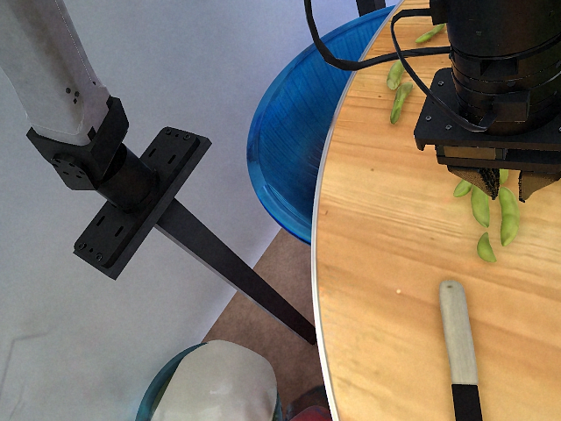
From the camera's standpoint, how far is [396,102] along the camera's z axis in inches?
17.44

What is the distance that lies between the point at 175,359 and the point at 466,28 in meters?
1.081

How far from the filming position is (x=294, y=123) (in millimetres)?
647

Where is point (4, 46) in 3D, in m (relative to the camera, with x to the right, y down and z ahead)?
(-0.193, -0.114, 0.275)

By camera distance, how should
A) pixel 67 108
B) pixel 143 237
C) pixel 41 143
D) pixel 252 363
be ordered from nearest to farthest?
1. pixel 67 108
2. pixel 41 143
3. pixel 143 237
4. pixel 252 363

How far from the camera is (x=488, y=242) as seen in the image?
1.097 feet

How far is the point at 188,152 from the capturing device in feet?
1.651

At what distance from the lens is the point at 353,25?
2.009ft

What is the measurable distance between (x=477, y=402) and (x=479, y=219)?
5.82 inches

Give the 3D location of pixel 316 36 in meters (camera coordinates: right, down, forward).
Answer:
(0.024, -0.118, 0.267)

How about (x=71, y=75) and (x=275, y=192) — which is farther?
(x=275, y=192)

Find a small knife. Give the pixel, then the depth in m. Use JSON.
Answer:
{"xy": [468, 410], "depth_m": 0.280}

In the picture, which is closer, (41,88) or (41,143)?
(41,88)

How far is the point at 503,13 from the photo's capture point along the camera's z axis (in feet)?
0.562

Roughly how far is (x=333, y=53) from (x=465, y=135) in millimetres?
443

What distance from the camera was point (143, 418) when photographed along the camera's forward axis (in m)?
1.032

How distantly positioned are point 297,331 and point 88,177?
710mm

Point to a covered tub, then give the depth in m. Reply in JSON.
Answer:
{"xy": [152, 388], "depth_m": 1.057}

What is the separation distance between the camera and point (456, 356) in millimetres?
297
